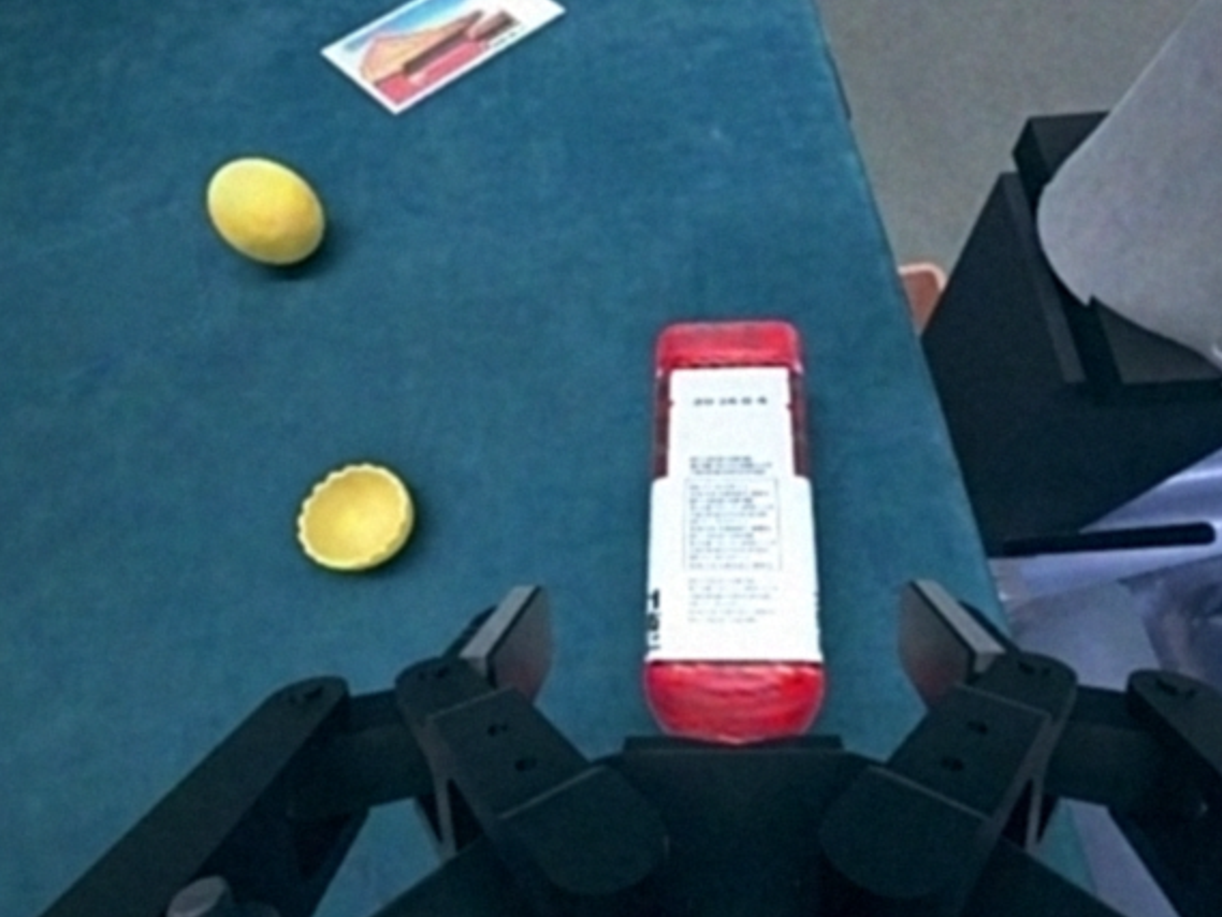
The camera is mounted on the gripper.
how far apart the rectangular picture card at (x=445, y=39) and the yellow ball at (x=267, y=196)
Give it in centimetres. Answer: Straight line: 19.9 centimetres.
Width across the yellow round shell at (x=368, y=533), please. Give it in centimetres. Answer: The yellow round shell at (x=368, y=533): about 4.9 centimetres.
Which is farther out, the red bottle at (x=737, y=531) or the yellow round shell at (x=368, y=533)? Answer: The yellow round shell is further away.
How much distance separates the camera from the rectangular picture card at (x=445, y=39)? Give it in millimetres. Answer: Approximately 412 millimetres.
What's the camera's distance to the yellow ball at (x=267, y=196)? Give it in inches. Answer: The camera is 12.0 inches from the yellow ball at (x=267, y=196).
